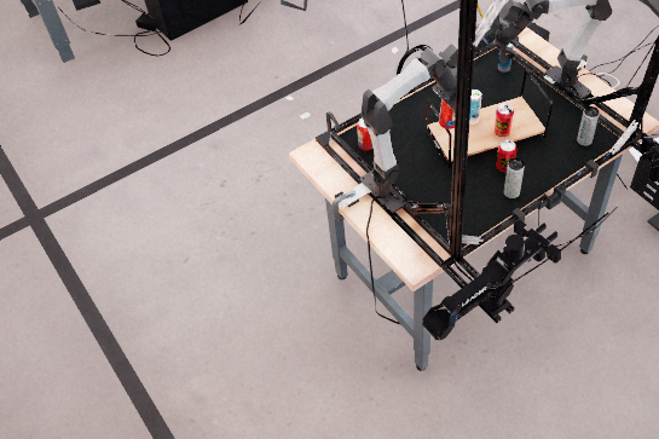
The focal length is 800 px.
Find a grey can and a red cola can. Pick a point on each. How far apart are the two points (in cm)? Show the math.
Grey can: pixel (585, 138), depth ≈ 296.9 cm
Red cola can: pixel (503, 125), depth ≈ 292.4 cm
Difference in the image plane ≈ 31.6 cm
Depth difference = 296.9 − 292.4 = 4.5 cm
Distance = √(difference in the image plane² + depth difference²) = √(31.6² + 4.5²) = 31.9 cm
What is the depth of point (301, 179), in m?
4.044
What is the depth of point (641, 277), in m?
3.630
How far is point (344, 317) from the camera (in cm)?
353.1
